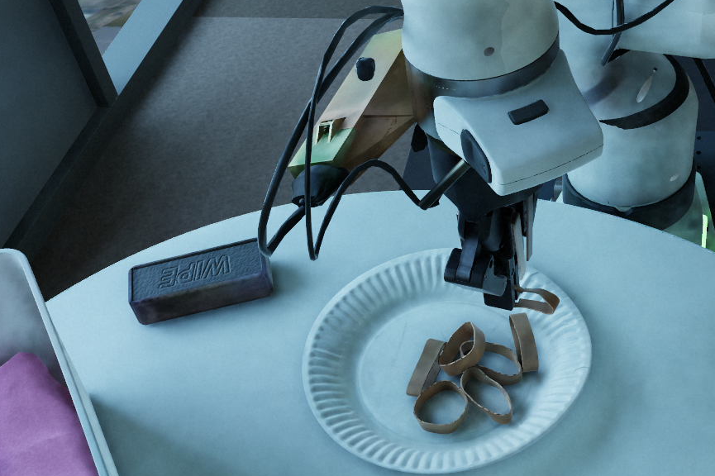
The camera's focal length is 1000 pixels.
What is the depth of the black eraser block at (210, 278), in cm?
87.7
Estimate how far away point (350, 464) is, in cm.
76.1
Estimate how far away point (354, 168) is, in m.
0.60
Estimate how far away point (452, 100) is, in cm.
55.4
